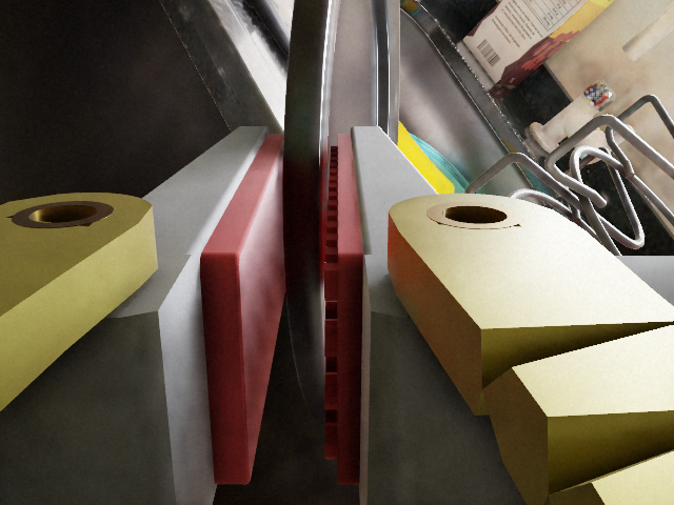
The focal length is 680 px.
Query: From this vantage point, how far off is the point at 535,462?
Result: 0.9 inches
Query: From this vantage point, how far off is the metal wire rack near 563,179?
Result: 12.7 inches
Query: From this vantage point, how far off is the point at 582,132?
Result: 12.0 inches
